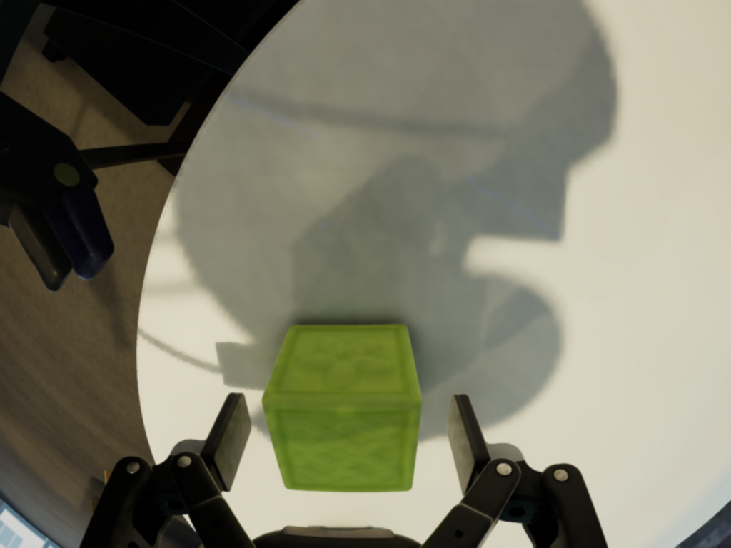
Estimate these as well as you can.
In this photo, does the yellow-green cube at <330, 401> lie less than 50 mm from the point the shot was taken from? Yes or no?
Answer:
no
how far is pixel <134, 158> from the yellow-green cube at <330, 401> in real life
Tell me briefly.
Answer:
Taking depth into account, the yellow-green cube at <330, 401> and pixel <134, 158> are 271 mm apart.
What distance is pixel <413, 347> from the camera at? Tell me briefly.
Answer:
Pixel <413, 347> appears at a camera distance of 163 mm.
Compared with pixel <111, 1>, is pixel <405, 148> closer to the camera? Yes or no?
Answer:
yes
